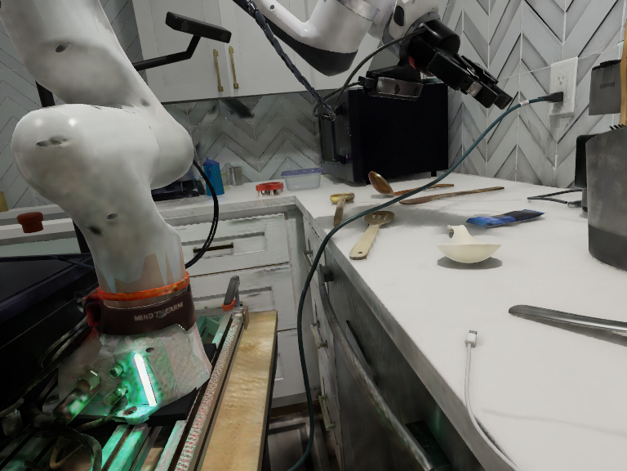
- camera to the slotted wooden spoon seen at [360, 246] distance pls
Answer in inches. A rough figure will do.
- around 23 in
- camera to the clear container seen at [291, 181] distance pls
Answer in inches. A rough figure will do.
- around 55 in
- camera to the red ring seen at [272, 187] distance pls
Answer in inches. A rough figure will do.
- around 52 in
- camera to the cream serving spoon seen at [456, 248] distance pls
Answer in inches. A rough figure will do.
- around 19 in
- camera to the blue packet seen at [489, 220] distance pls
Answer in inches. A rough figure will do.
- around 26 in
